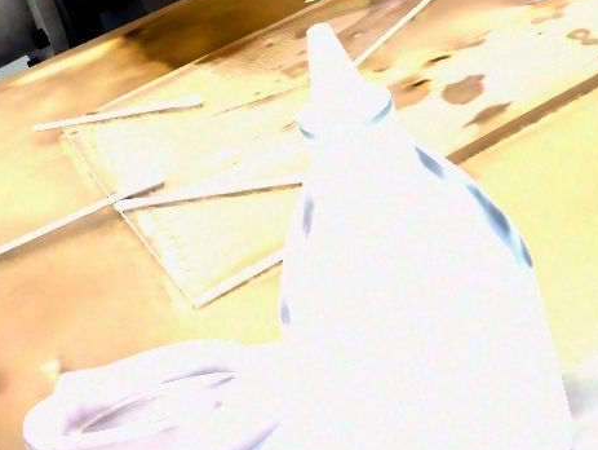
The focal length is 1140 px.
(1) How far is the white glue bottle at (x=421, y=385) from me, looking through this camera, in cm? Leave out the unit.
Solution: 17.6
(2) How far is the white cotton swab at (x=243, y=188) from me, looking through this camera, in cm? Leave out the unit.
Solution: 31.0
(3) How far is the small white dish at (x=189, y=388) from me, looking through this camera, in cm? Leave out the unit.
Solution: 22.6
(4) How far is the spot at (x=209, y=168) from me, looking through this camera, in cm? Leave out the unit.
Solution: 33.1
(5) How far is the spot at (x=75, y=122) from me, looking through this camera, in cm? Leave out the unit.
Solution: 38.8
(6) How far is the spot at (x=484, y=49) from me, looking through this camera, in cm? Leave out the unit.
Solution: 33.9
